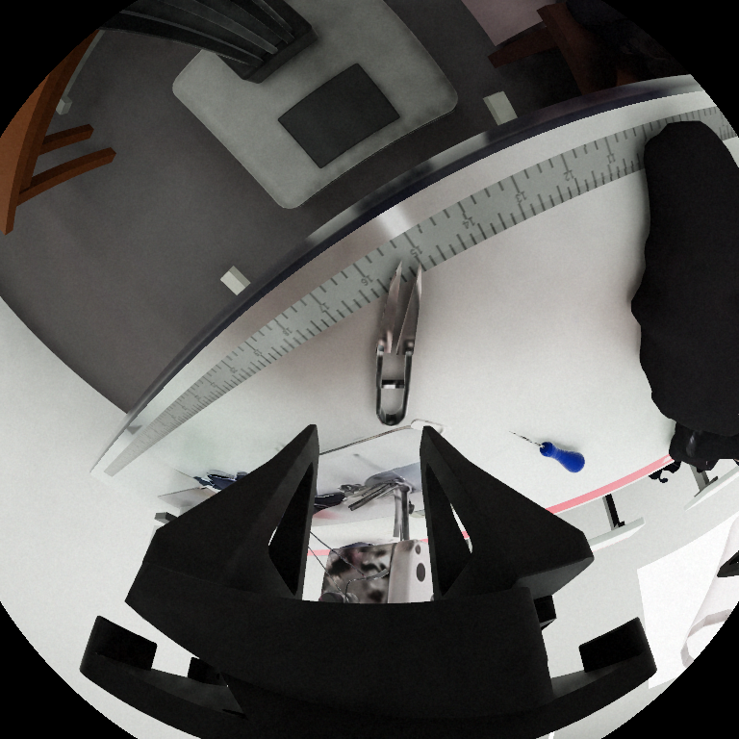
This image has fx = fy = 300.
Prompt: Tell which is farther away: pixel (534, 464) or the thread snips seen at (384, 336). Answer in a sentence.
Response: Between pixel (534, 464) and the thread snips seen at (384, 336), the object deeper in the scene is pixel (534, 464).

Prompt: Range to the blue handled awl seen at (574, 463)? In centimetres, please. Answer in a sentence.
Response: The distance from the camera to the blue handled awl seen at (574, 463) is 22.6 centimetres.

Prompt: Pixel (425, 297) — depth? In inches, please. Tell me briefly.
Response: The distance between the lens and pixel (425, 297) is 5.3 inches.

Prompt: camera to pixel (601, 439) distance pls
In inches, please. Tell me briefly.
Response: The camera is separated from pixel (601, 439) by 9.0 inches.

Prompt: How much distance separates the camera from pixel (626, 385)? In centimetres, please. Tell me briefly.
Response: The camera sees pixel (626, 385) at a depth of 17.4 centimetres.

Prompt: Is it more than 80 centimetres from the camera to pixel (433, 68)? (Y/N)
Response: N

